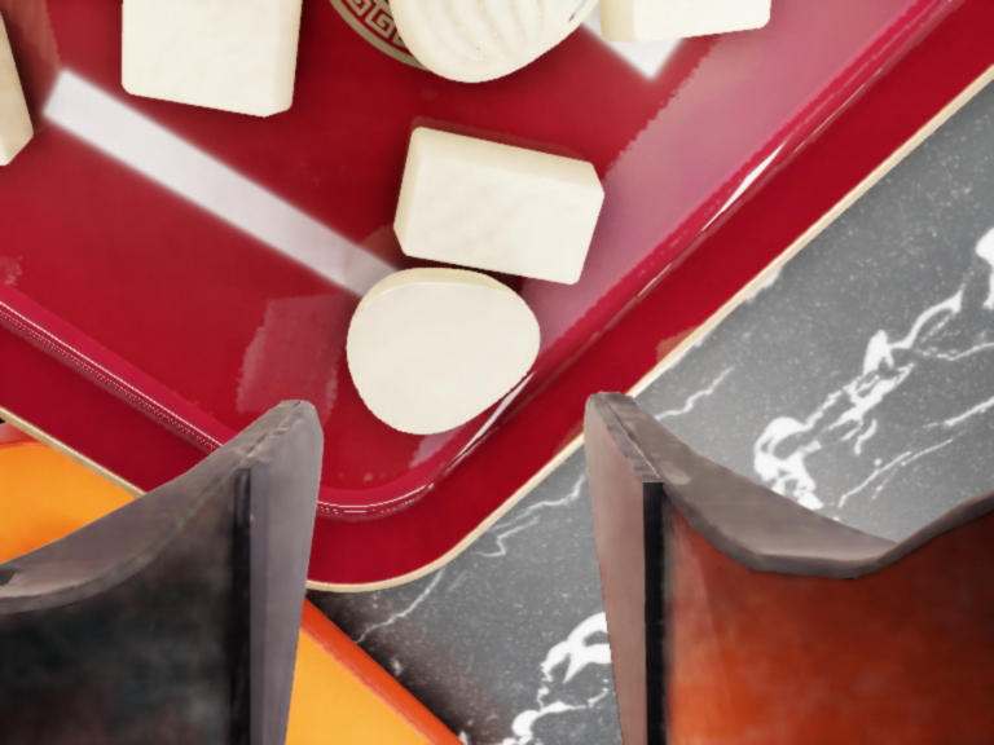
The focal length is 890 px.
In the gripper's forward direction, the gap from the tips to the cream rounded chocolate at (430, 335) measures 2.1 cm.
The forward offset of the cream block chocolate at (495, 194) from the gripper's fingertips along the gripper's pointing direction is 3.4 cm.
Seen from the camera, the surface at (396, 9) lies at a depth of 14.5 cm.
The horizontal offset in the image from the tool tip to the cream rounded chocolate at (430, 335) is 0.5 cm to the left.
